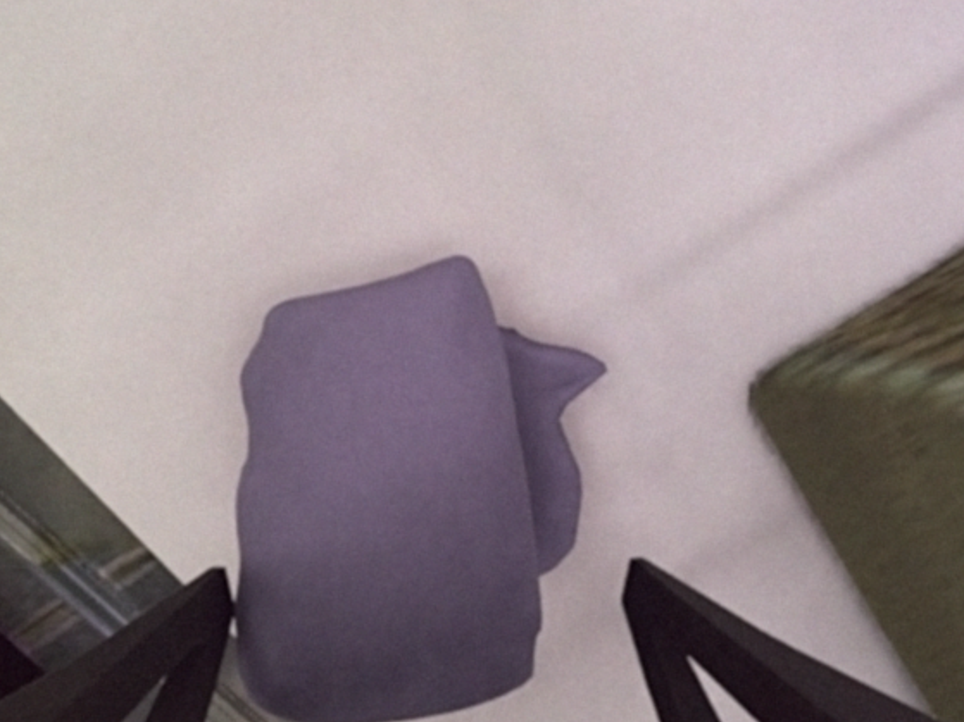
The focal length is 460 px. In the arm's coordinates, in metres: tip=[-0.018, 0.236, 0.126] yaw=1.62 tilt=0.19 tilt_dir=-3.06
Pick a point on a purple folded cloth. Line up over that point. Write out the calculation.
Purple folded cloth: at (421, 404)
Where the gripper would land: (428, 491)
Error right in the picture ≈ -0.002 m
Error up in the picture ≈ 0.042 m
Picture right, in the arm's axes = (cos(yaw), sin(yaw)) = (cos(1.62), sin(1.62)) = (-0.049, 0.999)
Picture up, in the arm's axes = (-sin(yaw), cos(yaw)) = (-0.999, -0.049)
Move = error right · picture right + error up · picture up = -0.002 · (-0.049, 0.999) + 0.042 · (-0.999, -0.049) = (-0.042, -0.004) m
New position = tip + move = (-0.018, 0.236) + (-0.042, -0.004) = (-0.060, 0.232) m
Length of the move = √((-0.042)² + (-0.004)²) = 0.042 m
Lined up to begin with (within 0.02 m)? 0.042 ≥ 0.02, so no
